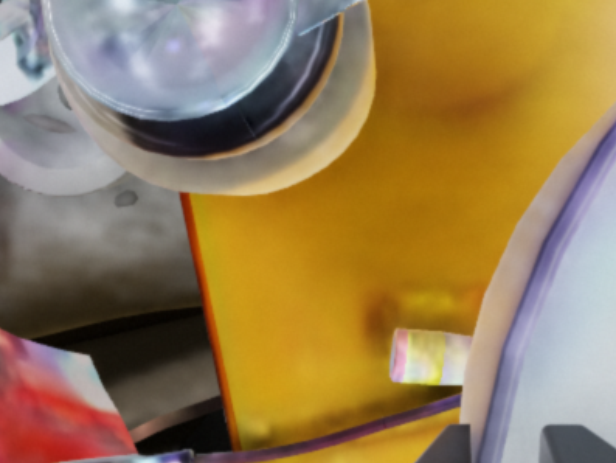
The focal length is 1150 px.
In this image, the depth of pixel column 461, row 64 is roughly 12.5 inches.
Between pixel column 500, row 359 and pixel column 411, row 66, the one closer to the camera is pixel column 500, row 359.
From the lens, pixel column 334, row 78 is about 9.3 inches away.
For pixel column 242, row 182 versus pixel column 95, row 261, closer to the camera is pixel column 242, row 182.
